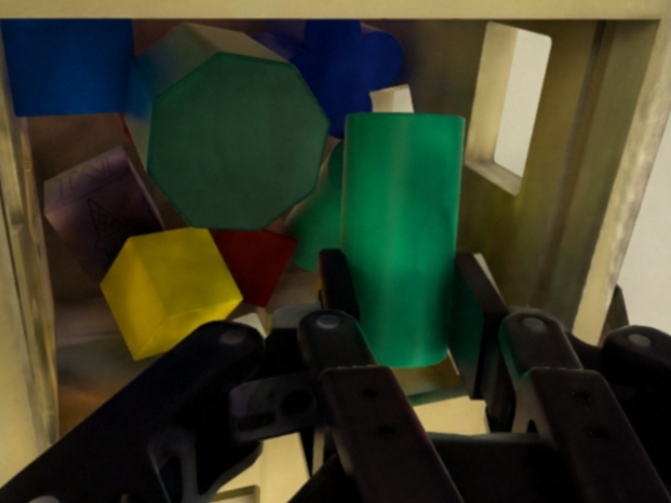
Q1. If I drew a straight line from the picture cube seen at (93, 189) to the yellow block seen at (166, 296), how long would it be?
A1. 0.041 m

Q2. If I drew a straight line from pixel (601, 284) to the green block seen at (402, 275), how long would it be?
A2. 0.046 m

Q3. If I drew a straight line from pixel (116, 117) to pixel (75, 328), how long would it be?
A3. 0.076 m

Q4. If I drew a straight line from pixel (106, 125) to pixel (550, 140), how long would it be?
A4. 0.144 m

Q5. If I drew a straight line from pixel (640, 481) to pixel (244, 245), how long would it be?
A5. 0.163 m

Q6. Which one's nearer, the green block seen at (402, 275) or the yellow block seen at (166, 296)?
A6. the green block

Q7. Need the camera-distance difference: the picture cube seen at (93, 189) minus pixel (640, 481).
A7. 0.116 m

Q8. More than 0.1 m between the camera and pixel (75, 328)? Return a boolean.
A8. true

